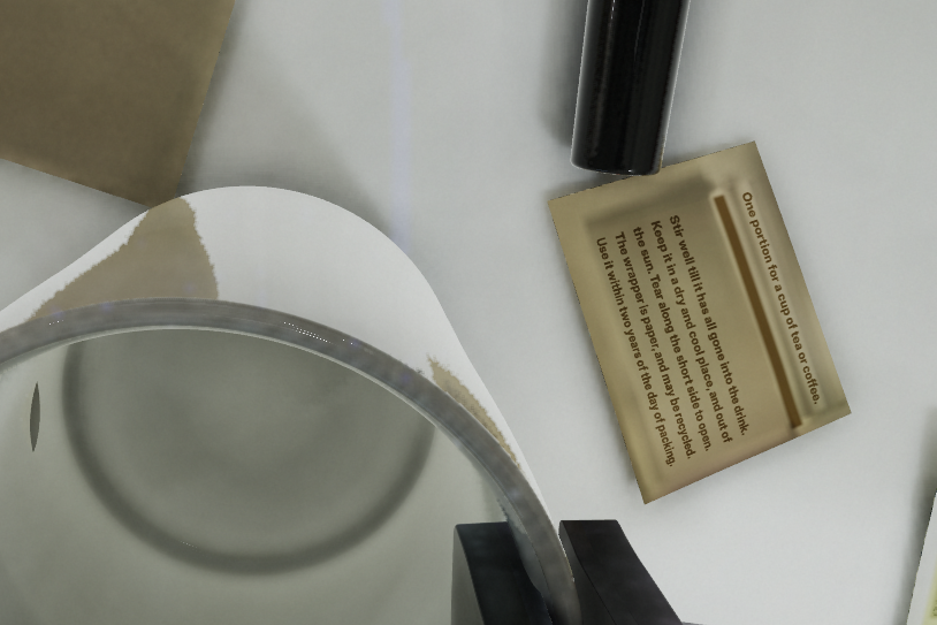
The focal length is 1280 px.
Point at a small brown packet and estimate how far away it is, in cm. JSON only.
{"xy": [695, 340], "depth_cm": 27.3}
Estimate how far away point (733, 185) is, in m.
0.266
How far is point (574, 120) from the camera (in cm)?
25.3
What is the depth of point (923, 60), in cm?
26.1
